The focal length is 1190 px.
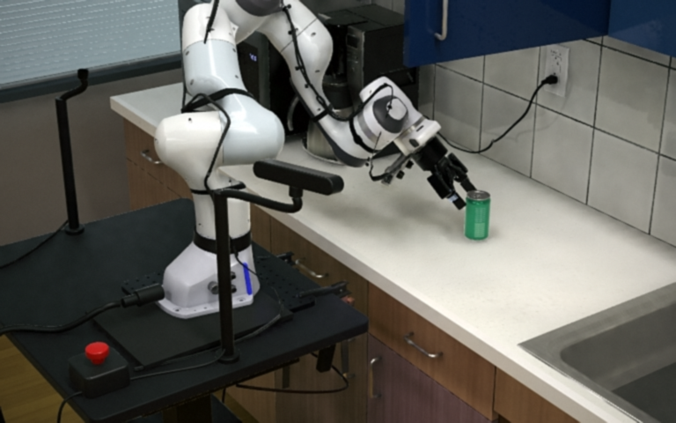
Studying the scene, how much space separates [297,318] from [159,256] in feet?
1.387

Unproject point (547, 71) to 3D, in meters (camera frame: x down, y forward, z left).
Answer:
(-0.341, 2.897, -0.511)

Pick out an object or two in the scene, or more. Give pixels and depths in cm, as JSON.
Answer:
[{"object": "wall outlet", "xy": [558, 53], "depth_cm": 284.9}, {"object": "green soda can", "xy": [481, 213], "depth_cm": 268.7}]

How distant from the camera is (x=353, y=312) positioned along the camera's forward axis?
242.5 centimetres

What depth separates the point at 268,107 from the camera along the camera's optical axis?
3184 millimetres

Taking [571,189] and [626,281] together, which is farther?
[571,189]

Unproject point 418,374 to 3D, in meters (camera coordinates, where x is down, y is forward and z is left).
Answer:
(0.356, 2.601, -0.177)

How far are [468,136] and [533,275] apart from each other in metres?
0.744

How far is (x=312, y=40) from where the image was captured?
2.534m

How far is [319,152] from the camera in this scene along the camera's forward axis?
10.329ft

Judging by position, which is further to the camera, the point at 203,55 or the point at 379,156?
the point at 379,156

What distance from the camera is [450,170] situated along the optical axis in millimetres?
2695

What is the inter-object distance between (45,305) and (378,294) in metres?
0.726

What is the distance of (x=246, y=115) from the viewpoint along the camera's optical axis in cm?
232.2

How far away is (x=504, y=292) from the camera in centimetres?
249.9

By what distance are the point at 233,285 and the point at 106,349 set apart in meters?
0.352

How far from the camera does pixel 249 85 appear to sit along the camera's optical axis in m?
3.220
